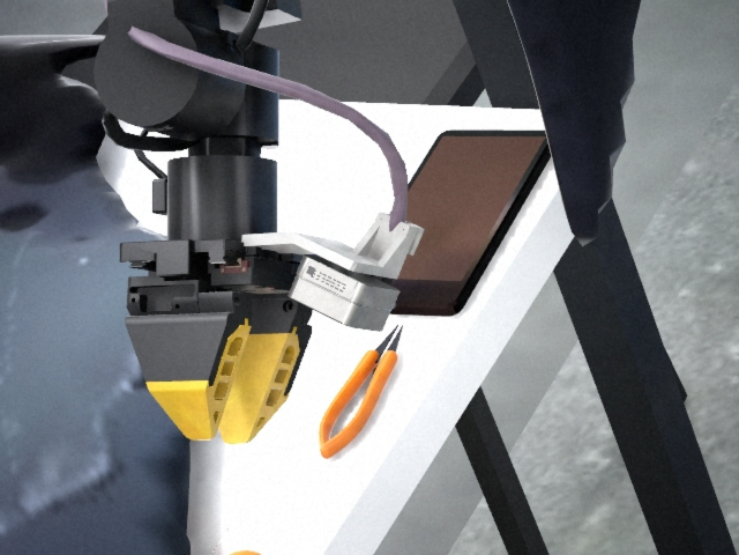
Q: What's the length of the vector from pixel 57,155 to the black garment at 575,43?
A: 0.51 m.
Q: please estimate depth for the black garment at 575,43
A: 1.48 m.
Q: Tell me the distance from the camera to pixel 57,155.
A: 1.89 m.
Q: Pixel 520,538 or pixel 109,486, which one's closer?
A: Pixel 109,486.
Q: Please compute the straight-line distance between pixel 520,538 and pixel 591,94.
A: 1.13 m.
Q: how far is it pixel 375,361 to pixel 122,212
A: 0.25 m.
